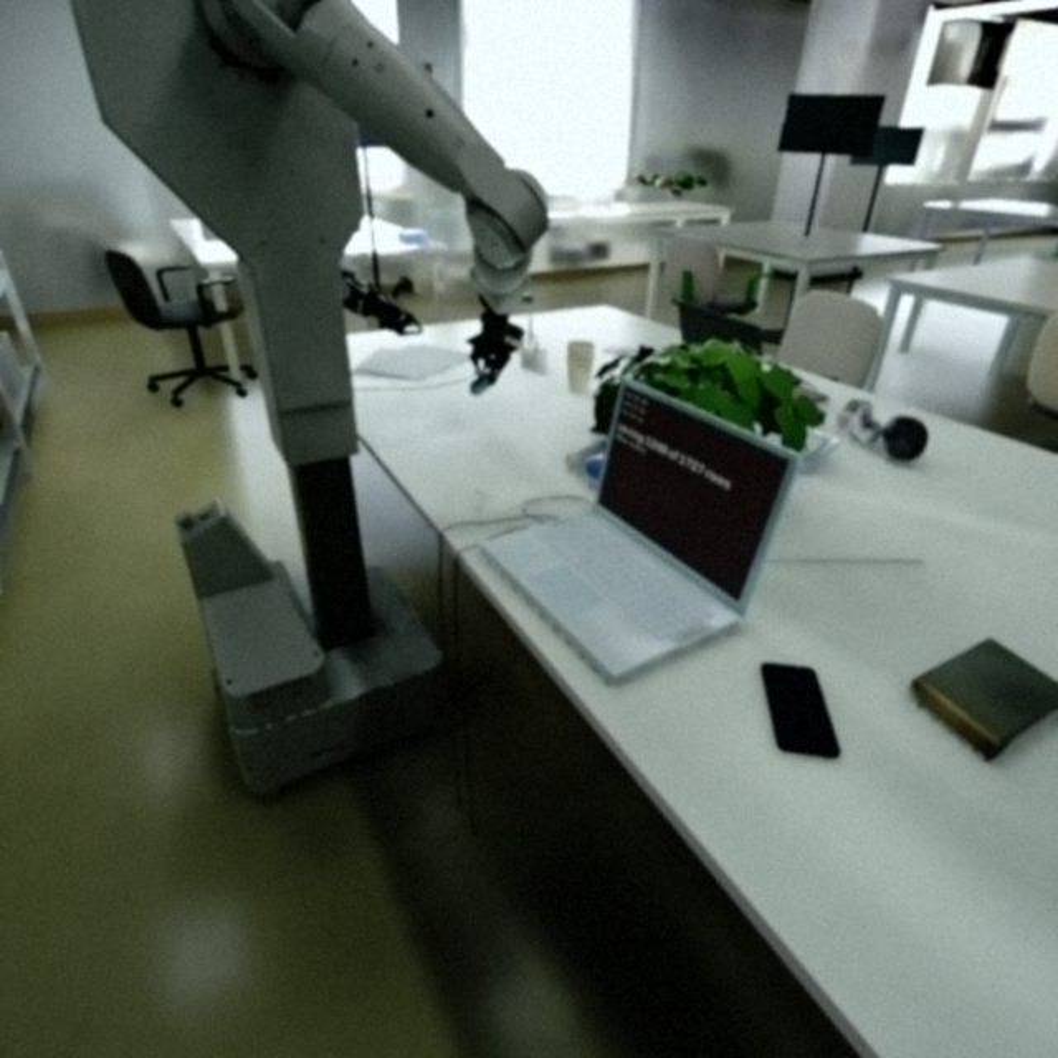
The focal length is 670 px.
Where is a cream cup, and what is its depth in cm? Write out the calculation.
Position in the image: (577, 382)
Edges: (580, 340), (580, 395)
Apparent span = 395 - 340 = 55 px
True span ≈ 14.8 cm
Depth = focal length × true span / apparent span = 670 × 14.8 / 55 = 180.3 cm
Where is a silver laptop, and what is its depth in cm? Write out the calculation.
Position in the image: (695, 473)
Edges: (565, 637), (743, 430)
Apparent span = √((743 - 565)² + (637 - 430)²) = 273 px
True span ≈ 38.2 cm
Depth = focal length × true span / apparent span = 670 × 38.2 / 273 = 93.8 cm
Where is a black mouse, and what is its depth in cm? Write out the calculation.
Position in the image: (900, 440)
Edges: (905, 415), (905, 461)
Apparent span = 461 - 415 = 46 px
True span ≈ 10.0 cm
Depth = focal length × true span / apparent span = 670 × 10.0 / 46 = 145.7 cm
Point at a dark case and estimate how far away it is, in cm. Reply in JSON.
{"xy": [976, 685], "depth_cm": 83.4}
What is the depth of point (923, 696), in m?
0.836
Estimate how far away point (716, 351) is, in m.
1.232
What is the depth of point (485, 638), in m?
2.071
